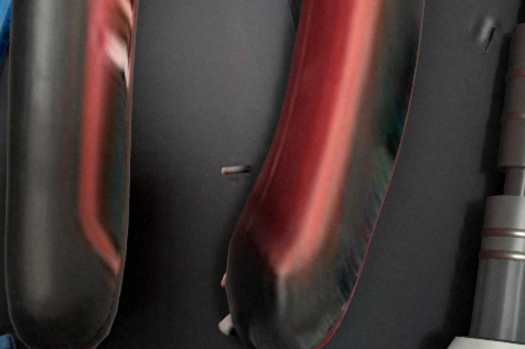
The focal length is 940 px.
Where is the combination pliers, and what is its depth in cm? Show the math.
Location: (281, 238)
Edges: (265, 159), (385, 195)
Apparent size = √((385 − 265)² + (195 − 159)²) = 125 px
True size ≈ 1.7 cm
Distance from the camera = focal length × true size ÷ apparent size = 940 × 1.7 ÷ 125 = 12.8 cm
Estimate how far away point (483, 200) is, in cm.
14.8
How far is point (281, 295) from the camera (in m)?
0.126
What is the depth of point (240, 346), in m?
0.150
